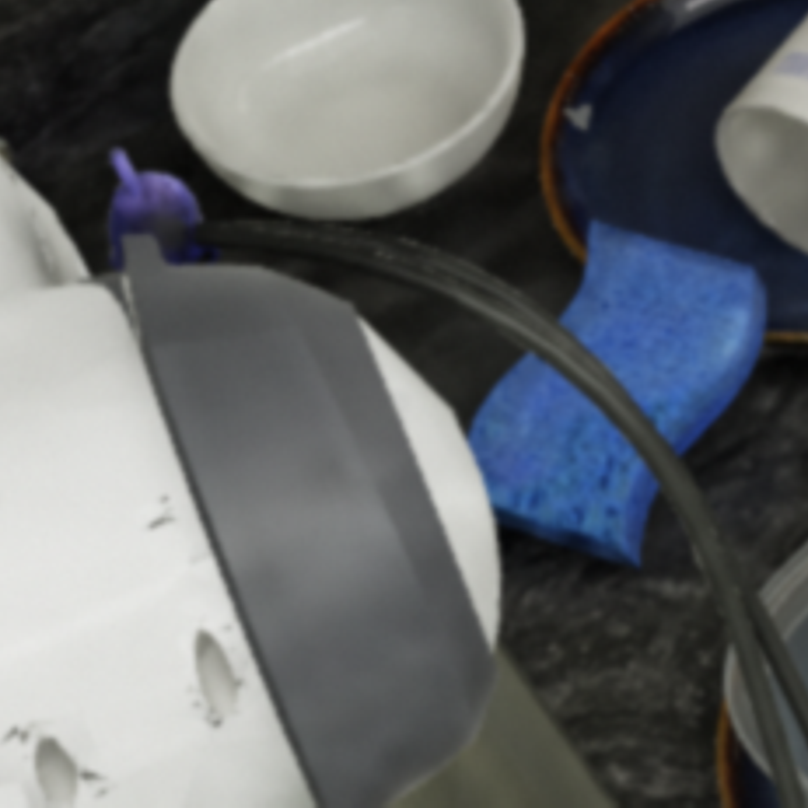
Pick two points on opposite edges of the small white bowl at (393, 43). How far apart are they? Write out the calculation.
True span: about 14.0 cm
Edge pixels: (172, 76), (521, 76)
Span in pixels = 521 - 172 = 349 px
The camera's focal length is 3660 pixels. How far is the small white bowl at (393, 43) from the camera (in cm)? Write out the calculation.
Depth = focal length * true span / span in pixels = 3660 * 14.0 / 349 = 146.8 cm
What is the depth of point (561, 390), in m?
1.306
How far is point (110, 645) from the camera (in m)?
0.618
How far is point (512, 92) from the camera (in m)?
1.403
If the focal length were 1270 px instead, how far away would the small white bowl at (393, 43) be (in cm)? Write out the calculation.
Depth = focal length * true span / span in pixels = 1270 * 14.0 / 349 = 50.9 cm
